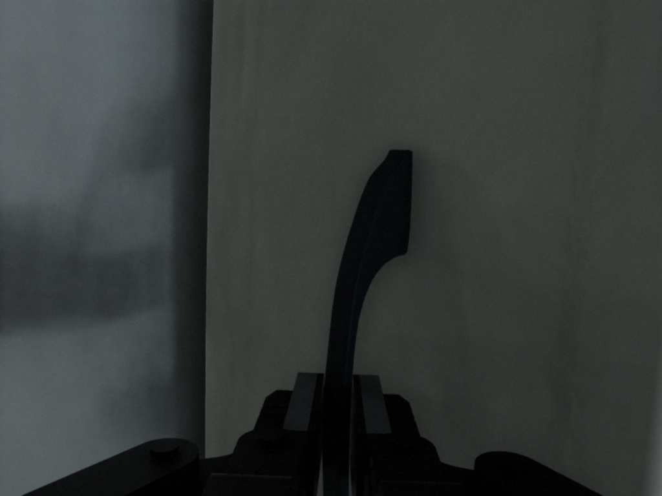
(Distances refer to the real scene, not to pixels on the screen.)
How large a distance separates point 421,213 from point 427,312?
1.00 inches

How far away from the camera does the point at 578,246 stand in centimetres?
12.4

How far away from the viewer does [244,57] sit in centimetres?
19.2

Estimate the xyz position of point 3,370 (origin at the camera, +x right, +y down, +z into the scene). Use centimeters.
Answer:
(-10.6, 4.0, 19.1)

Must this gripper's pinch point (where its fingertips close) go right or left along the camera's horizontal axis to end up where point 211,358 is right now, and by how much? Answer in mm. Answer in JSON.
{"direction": "left", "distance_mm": 45}

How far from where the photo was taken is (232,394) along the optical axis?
0.207 m

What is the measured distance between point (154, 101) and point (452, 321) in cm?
13.8

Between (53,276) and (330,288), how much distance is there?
0.316 feet

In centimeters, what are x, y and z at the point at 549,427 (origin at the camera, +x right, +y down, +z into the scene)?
(4.8, 4.0, 13.1)

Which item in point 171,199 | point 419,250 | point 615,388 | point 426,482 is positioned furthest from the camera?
point 171,199

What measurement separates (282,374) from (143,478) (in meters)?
0.096

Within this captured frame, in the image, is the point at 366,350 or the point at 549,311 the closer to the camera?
the point at 549,311

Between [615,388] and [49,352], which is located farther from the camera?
[49,352]

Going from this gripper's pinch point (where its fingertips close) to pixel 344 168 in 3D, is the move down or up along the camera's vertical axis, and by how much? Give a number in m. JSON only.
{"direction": "up", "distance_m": 0.066}

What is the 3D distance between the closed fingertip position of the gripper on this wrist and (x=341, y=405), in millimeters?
11

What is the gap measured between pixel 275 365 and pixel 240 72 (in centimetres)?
9.6

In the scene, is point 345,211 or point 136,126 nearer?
point 345,211

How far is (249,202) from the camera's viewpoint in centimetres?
19.6

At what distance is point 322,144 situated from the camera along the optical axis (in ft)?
0.566

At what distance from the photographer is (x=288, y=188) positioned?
0.183 m

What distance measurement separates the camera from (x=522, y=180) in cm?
13.2

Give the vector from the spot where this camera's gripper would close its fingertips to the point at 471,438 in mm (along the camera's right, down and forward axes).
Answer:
(33, 3, -3)

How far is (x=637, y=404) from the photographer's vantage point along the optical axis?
4.62 inches

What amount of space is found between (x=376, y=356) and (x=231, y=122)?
0.301 ft

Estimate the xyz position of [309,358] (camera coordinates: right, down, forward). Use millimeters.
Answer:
(-6, 34, 182)

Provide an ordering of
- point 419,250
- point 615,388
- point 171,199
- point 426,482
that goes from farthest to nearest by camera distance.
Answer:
point 171,199
point 419,250
point 615,388
point 426,482

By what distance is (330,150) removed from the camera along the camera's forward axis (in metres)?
0.171
